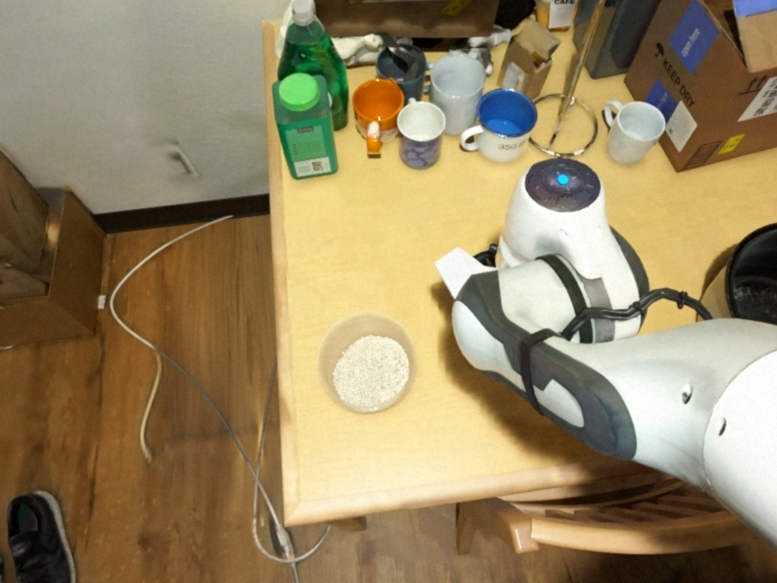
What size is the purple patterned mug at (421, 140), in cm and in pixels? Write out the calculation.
Actual size ≈ 11.6 cm
Edges: (421, 101), (421, 169)
Size in the image = 169 - 101 = 68 px
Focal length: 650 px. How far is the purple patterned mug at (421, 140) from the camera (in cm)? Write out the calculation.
Distance = focal length * actual size / size in the image = 650 * 11.6 / 68 = 110.9 cm
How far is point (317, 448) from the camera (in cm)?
89.6
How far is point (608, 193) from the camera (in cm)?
109.1
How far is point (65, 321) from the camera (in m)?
1.683
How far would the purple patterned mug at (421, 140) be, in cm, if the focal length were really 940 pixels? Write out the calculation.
Distance = focal length * actual size / size in the image = 940 * 11.6 / 68 = 160.4 cm
